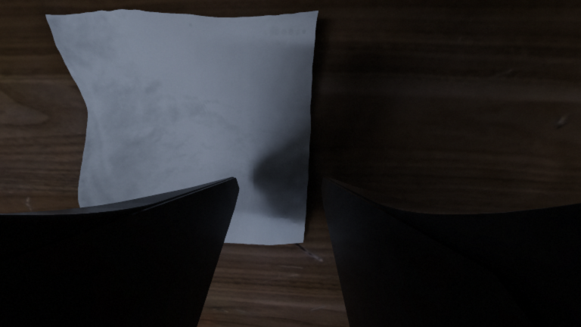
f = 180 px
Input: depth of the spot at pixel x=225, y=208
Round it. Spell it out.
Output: nine centimetres
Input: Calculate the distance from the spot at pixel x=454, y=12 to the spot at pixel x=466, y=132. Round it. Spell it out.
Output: seven centimetres
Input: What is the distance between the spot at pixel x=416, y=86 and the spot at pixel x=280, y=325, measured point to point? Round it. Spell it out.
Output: twenty-two centimetres
